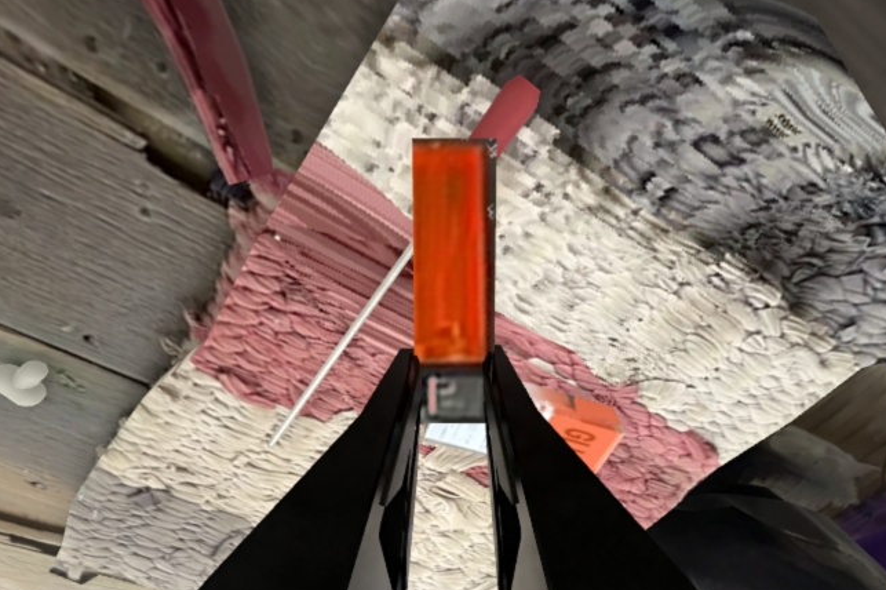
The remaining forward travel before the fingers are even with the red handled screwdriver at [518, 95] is 0.08 m.
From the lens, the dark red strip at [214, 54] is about 0.18 m away.
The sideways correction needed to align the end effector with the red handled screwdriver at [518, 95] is 0.02 m to the right.
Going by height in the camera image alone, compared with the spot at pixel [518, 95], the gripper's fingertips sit lower.
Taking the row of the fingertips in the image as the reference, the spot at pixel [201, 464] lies below it.
